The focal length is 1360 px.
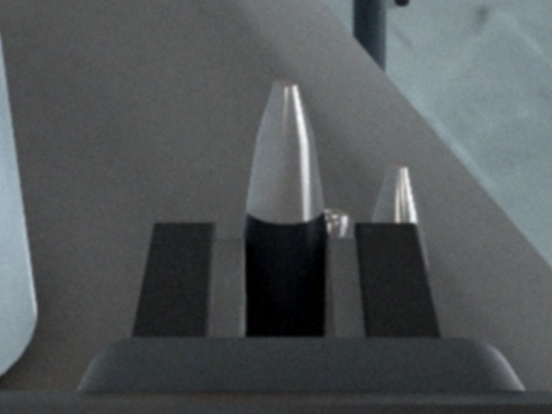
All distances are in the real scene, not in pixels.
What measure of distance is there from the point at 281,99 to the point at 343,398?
0.081 metres

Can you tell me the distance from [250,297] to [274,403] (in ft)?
0.285

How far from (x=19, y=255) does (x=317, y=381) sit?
0.239 metres

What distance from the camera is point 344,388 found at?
0.215 feet

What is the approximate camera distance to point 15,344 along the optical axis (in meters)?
0.310

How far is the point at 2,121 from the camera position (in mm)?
275

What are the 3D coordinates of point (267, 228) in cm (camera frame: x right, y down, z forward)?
(-0.1, 0.2, 14.1)

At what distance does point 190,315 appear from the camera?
13.0cm

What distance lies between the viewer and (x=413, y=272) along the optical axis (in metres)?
0.136

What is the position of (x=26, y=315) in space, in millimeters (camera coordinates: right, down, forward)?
(-57, 25, 311)

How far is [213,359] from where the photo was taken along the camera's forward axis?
71 mm

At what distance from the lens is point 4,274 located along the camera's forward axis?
29.3 cm

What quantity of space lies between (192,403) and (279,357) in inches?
0.53

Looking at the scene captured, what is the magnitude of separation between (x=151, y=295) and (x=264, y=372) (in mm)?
65

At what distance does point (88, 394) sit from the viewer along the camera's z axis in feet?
0.195

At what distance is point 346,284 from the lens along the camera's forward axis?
0.136m

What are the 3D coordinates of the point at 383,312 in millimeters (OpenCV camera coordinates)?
(10, 10, 131)
